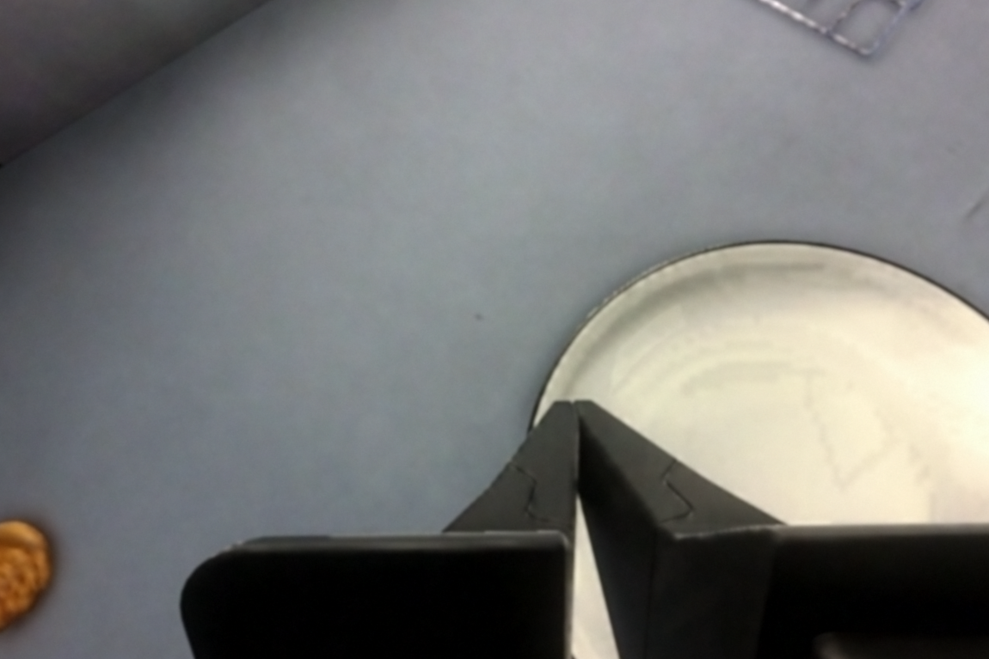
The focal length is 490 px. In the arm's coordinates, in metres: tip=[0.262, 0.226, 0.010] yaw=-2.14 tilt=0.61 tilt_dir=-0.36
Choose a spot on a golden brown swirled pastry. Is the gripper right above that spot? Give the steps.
Golden brown swirled pastry: at (25, 574)
Spot straight below the gripper: (582, 435)
Gap right in the picture ≈ -0.246 m
Gap up in the picture ≈ -0.055 m
Picture right, in the arm's axes = (cos(yaw), sin(yaw)) = (cos(-2.14), sin(-2.14)) = (-0.539, -0.842)
Picture up, in the arm's axes = (-sin(yaw), cos(yaw)) = (0.842, -0.539)
Move = gap right · picture right + gap up · picture up = -0.246 · (-0.539, -0.842) + (-0.055) · (0.842, -0.539) = (0.086, 0.237) m
New position = tip + move = (0.262, 0.226) + (0.086, 0.237) = (0.348, 0.463) m
Distance to move = √(0.086² + 0.237²) = 0.252 m
Lined up (within 0.02 m)? 0.252 ≥ 0.02, so no
